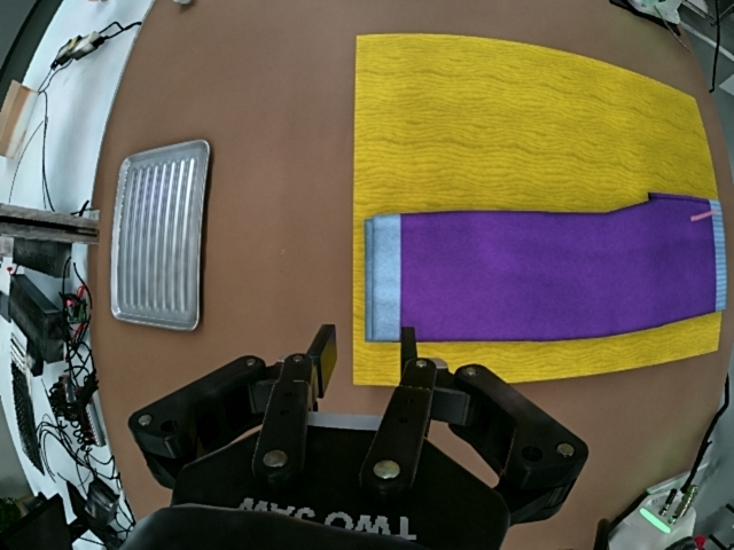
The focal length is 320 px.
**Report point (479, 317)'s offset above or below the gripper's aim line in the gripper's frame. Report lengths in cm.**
down by 2.4 centimeters

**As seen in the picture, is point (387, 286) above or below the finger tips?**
above

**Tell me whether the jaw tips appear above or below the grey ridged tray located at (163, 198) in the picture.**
below

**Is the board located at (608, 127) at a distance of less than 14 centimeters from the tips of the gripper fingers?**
no

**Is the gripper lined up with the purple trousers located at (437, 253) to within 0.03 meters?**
no

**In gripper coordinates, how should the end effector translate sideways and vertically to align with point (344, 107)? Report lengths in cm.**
left by 5.0 centimeters, up by 19.1 centimeters

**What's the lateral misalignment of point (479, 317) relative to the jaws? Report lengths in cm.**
right by 8.7 centimeters

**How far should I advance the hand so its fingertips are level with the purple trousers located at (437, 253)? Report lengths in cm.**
about 11.3 centimeters

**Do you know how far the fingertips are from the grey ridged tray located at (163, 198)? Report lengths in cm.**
about 38.9 centimeters

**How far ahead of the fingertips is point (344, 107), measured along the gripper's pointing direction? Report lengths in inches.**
about 9.4 inches

